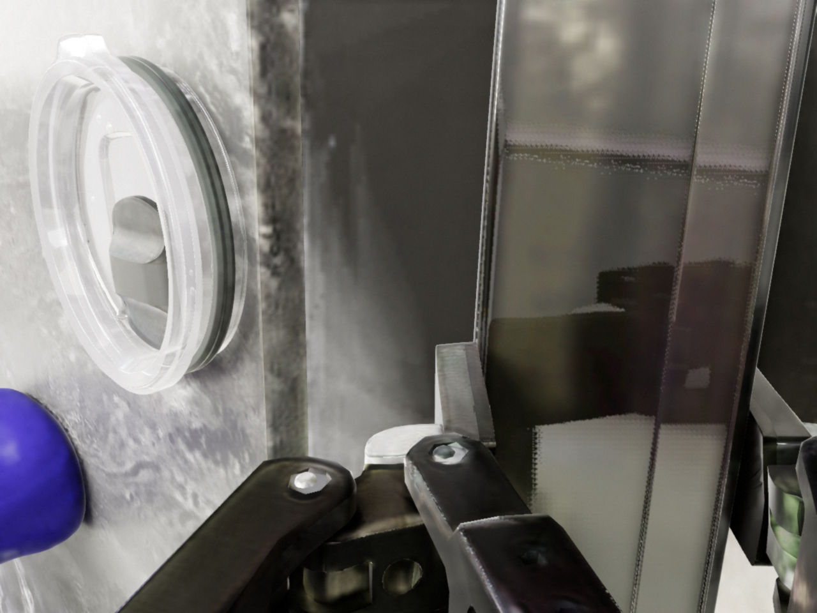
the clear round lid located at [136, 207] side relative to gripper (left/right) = Left
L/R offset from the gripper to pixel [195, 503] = 10 cm left
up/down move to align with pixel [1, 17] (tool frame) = 5 cm up
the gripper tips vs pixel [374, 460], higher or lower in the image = Higher
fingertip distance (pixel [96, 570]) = 27 cm
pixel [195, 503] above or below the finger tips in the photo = Below
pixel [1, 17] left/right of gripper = Left
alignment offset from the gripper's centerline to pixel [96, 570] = 15 cm left, then 15 cm down
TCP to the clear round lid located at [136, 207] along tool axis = 8 cm
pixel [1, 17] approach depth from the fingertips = 17 cm
